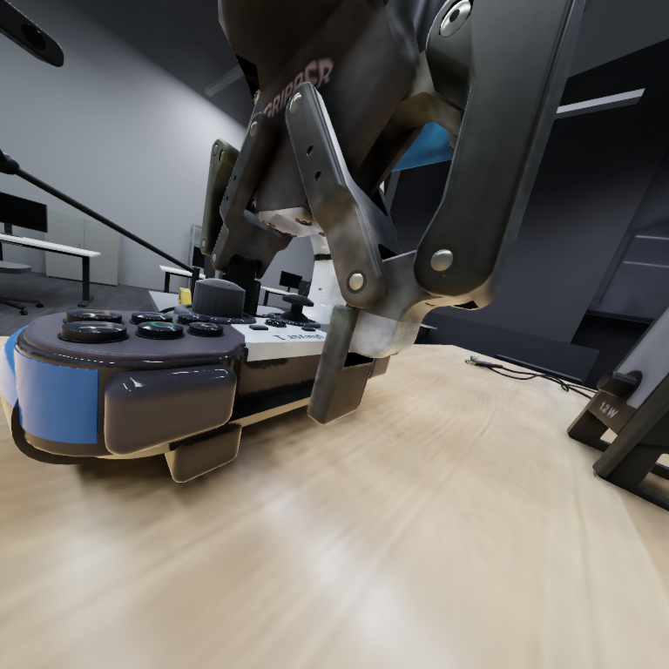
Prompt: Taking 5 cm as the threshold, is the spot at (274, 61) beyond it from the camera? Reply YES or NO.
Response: YES

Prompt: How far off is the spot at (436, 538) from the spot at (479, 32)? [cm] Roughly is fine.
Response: 12

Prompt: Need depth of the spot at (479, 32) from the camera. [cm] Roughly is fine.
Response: 4

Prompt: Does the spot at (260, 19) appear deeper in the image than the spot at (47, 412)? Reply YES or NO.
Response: YES

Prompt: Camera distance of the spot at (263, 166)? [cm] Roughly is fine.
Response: 8

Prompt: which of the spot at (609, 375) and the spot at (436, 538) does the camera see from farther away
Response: spot at (609, 375)

